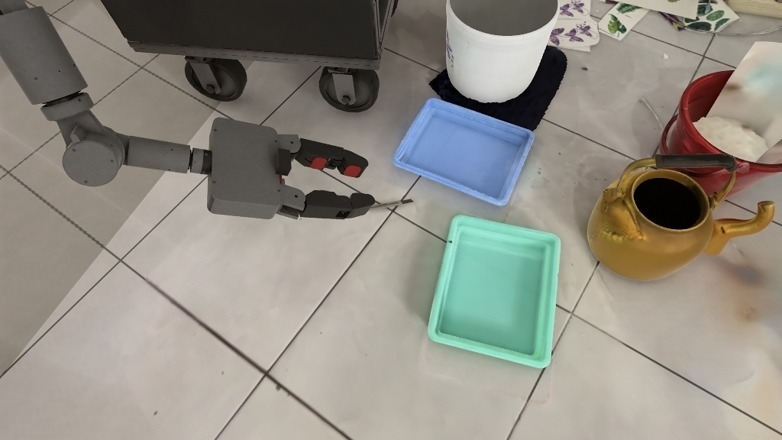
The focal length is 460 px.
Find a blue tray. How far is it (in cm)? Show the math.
Location: (473, 160)
Edge pixels: (410, 127), (520, 170)
Apparent span = √((520 - 410)² + (170 - 127)²) = 118 px
Real span ≈ 26.8 cm
Distance from the camera = focal length × real span / apparent span = 460 × 26.8 / 118 = 104.5 cm
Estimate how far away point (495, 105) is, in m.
1.126
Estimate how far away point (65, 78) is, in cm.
60.8
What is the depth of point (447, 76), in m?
1.182
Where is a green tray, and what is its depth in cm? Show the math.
Location: (499, 278)
Edge pixels: (438, 278), (555, 302)
Apparent span = √((555 - 438)² + (302 - 278)²) = 119 px
Real span ≈ 21.9 cm
Distance from the camera = focal length × real span / apparent span = 460 × 21.9 / 119 = 84.7 cm
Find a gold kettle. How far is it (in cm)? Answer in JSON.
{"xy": [658, 237], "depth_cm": 79.5}
